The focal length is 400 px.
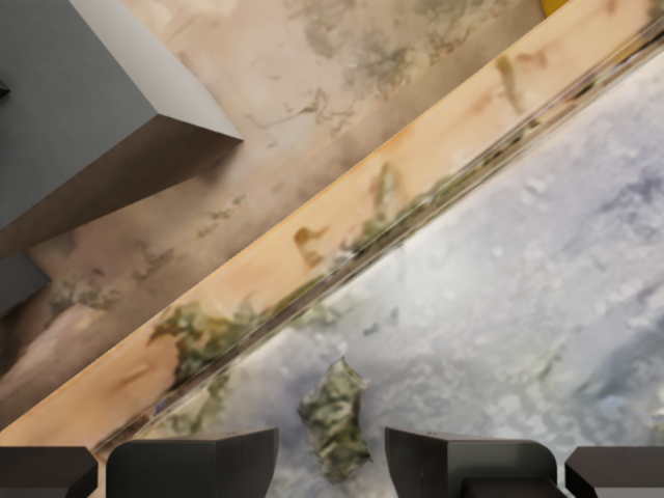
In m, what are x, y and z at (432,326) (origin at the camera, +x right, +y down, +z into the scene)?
(0.047, 0.036, 0.189)

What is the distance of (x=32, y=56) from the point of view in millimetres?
160

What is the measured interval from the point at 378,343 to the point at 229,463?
0.092m

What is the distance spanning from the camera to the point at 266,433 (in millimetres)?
149

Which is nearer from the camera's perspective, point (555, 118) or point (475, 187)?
point (475, 187)

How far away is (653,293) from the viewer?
19.0 cm

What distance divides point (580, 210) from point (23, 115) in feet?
0.813

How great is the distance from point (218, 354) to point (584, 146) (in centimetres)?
20.9

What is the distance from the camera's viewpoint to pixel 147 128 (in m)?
0.183

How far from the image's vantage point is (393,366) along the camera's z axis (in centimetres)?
18.9

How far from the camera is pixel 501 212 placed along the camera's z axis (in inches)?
7.50

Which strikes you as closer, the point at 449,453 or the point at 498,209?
the point at 449,453

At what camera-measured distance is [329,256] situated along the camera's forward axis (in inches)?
8.42

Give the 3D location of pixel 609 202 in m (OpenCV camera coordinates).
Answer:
(0.132, -0.022, 0.191)

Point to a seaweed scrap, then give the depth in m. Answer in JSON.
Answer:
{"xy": [331, 436], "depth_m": 0.187}

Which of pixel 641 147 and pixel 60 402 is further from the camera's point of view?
pixel 60 402

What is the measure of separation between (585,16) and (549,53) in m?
0.028

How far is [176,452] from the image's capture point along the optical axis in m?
0.106
